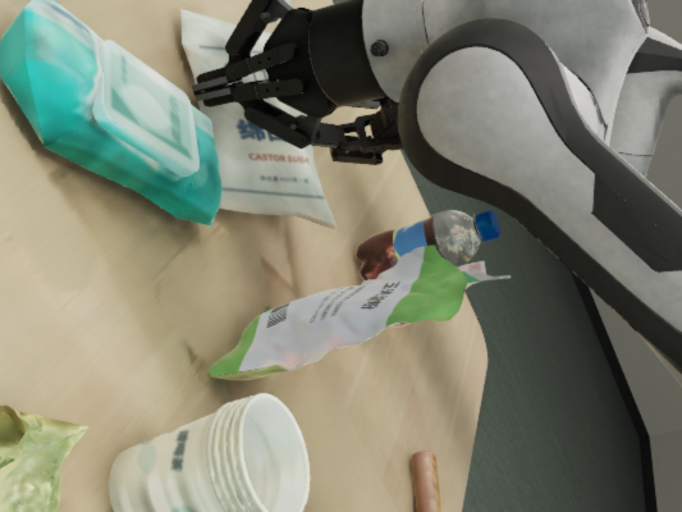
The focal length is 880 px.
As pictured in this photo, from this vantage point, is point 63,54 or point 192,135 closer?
point 63,54

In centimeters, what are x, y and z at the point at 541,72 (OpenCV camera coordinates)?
(10.8, -9.9, 47.8)

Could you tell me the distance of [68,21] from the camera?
545 mm

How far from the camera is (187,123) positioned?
626mm

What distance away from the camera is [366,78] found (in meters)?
0.63

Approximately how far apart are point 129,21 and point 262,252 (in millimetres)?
224

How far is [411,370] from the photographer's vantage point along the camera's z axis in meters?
1.02

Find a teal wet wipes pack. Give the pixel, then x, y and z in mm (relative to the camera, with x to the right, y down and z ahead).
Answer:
[170,146], at (-115, -74, 596)

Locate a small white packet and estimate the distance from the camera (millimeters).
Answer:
(475, 274), 826 millimeters

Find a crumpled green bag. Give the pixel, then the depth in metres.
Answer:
(49, 439), 0.438 metres

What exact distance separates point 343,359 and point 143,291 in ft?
0.99

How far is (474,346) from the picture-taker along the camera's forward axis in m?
1.27

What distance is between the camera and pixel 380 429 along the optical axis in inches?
35.01

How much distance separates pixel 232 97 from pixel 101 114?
185 mm

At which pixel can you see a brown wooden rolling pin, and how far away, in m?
[424, 465], 0.915 m

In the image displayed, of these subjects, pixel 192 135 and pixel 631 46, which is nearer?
pixel 631 46

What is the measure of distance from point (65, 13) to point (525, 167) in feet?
0.98

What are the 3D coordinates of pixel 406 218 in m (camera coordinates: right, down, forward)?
(0.087, -0.050, 1.175)

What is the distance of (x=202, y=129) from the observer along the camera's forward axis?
0.65 m

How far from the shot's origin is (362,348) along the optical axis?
2.992 ft

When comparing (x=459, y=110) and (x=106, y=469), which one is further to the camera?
(x=106, y=469)
